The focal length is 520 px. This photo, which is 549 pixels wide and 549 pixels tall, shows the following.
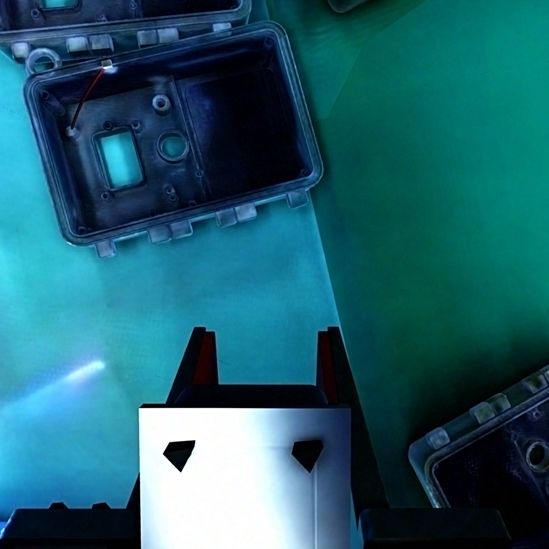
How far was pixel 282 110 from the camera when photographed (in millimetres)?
303

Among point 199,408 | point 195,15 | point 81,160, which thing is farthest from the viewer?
point 81,160

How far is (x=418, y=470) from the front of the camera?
0.931 feet

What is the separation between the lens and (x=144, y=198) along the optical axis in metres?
0.295

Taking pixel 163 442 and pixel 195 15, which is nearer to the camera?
pixel 163 442

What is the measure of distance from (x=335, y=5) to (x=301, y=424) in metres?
0.299

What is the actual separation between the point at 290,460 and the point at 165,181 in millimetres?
251

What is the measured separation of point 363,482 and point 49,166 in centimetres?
22.6

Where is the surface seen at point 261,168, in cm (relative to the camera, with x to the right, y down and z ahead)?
(-0.8, -6.2, 30.1)

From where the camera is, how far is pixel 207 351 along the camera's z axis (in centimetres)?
15.1

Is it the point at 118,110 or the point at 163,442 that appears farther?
the point at 118,110

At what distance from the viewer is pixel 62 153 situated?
286 millimetres

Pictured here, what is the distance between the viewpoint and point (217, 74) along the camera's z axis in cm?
30.1

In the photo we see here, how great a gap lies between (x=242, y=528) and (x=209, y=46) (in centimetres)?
25.8

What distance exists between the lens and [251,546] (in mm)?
67

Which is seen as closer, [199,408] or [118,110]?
[199,408]

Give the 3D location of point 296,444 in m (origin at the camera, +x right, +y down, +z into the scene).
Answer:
(0.003, 0.022, 0.065)

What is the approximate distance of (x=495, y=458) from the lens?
0.309m

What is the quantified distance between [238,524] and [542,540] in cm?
30.7

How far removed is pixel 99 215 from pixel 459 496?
0.266 metres

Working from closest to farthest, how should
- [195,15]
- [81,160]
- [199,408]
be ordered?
1. [199,408]
2. [195,15]
3. [81,160]

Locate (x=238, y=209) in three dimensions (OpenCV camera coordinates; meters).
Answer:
(-0.019, -0.034, 0.270)

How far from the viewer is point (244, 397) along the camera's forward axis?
7.6cm
